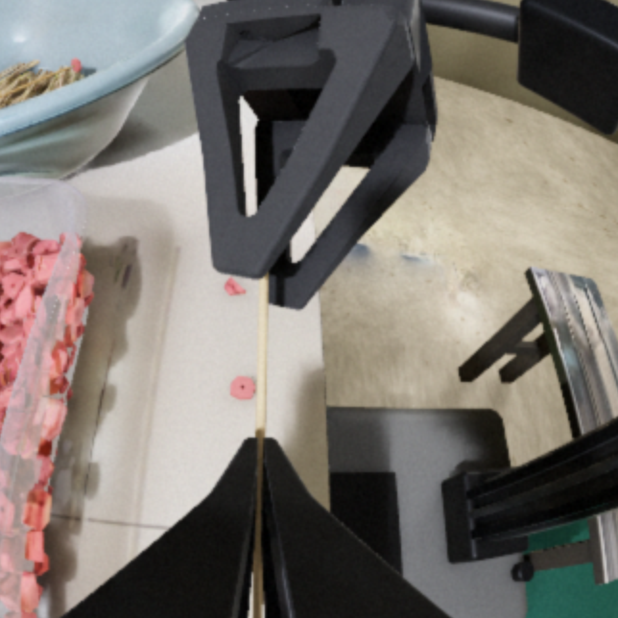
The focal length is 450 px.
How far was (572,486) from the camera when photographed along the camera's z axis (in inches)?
18.66

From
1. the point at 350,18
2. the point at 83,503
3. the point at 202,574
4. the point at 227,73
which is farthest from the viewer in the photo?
the point at 83,503

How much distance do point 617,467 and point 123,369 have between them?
0.499m

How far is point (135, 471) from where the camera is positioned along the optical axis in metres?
0.221

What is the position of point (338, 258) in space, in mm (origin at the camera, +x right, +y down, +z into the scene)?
(9, -16, 143)

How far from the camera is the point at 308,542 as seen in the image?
6.0 cm

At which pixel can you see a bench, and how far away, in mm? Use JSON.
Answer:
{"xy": [590, 331], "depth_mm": 835}

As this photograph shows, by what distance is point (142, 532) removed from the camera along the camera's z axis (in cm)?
20.4

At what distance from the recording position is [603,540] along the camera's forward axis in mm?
586

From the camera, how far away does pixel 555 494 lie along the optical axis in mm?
501

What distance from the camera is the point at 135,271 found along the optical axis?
0.951 ft

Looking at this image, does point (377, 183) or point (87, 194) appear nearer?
point (377, 183)

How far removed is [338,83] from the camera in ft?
0.338

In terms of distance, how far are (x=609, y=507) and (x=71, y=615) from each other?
1.841 feet

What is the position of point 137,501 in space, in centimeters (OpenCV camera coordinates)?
(-9.0, 10.3, 21.2)

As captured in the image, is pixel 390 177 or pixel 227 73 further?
pixel 390 177

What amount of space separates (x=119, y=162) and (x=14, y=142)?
0.386 feet

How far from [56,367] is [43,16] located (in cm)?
42.4
